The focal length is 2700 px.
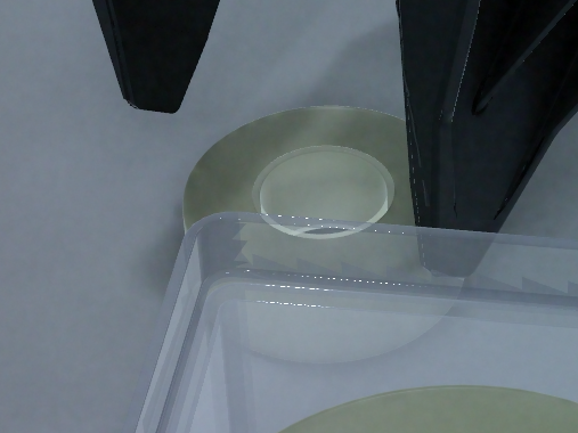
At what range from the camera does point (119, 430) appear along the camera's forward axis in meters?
0.438

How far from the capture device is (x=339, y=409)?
281 mm

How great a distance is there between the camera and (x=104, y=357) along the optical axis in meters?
0.451

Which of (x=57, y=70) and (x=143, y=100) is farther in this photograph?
(x=57, y=70)

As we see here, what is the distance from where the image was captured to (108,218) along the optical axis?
0.477 metres

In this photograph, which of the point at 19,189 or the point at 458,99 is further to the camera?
the point at 19,189

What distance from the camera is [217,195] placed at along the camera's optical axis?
452mm

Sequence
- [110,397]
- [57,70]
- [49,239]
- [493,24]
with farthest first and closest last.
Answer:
[57,70] → [49,239] → [110,397] → [493,24]

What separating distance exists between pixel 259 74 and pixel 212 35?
0.015 metres

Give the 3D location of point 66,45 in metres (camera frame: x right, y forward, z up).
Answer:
(-0.042, 0.516, 0.033)

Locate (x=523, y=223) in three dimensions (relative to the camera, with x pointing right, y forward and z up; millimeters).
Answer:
(41, 470, -1)

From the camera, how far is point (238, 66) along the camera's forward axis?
0.508 m

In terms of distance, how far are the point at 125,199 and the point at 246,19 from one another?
0.056 metres

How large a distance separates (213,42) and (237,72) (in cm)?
1.1

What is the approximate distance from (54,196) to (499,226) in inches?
3.61

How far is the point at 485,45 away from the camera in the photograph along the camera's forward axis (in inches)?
15.80

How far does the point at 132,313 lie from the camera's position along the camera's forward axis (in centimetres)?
45.8

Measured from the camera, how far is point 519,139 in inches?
16.61

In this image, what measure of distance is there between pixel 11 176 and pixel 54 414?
0.203 feet

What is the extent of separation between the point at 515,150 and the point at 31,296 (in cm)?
9.2

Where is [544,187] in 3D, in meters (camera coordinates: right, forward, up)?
(0.045, 0.477, 0.005)

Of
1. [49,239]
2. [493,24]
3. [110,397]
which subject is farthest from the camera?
[49,239]
